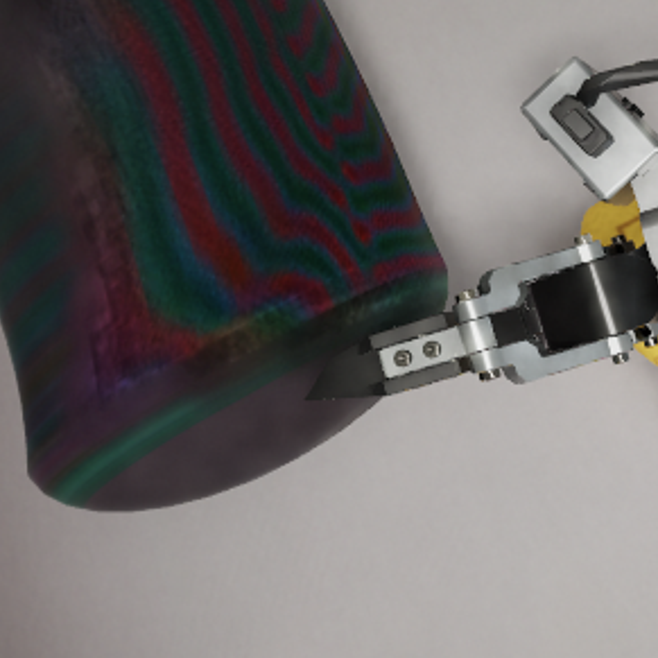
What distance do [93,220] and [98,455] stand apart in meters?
0.077

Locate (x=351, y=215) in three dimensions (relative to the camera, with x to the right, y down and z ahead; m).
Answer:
(0.008, -0.038, 0.501)

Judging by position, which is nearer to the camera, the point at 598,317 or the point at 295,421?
the point at 598,317

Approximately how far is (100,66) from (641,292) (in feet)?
0.631

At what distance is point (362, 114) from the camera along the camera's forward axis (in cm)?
53.4

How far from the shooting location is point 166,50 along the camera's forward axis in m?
0.496

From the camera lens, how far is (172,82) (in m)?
0.494

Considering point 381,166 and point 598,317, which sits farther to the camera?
point 381,166

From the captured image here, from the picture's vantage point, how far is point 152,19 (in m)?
0.497

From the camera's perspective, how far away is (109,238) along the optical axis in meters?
0.491

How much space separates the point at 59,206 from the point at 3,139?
0.032 m

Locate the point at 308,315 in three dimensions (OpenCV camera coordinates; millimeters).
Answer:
(-7, -5, 481)

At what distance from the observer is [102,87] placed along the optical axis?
494 millimetres

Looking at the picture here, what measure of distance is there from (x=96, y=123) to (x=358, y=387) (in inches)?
4.86

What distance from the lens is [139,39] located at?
0.495 m

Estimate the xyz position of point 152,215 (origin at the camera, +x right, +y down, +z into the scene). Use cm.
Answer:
(-5.8, -3.7, 48.7)

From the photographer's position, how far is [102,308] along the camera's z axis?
489 mm

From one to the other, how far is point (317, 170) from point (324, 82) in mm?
39

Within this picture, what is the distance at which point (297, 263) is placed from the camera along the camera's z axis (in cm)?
48.5

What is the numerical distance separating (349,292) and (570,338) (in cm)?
7.3
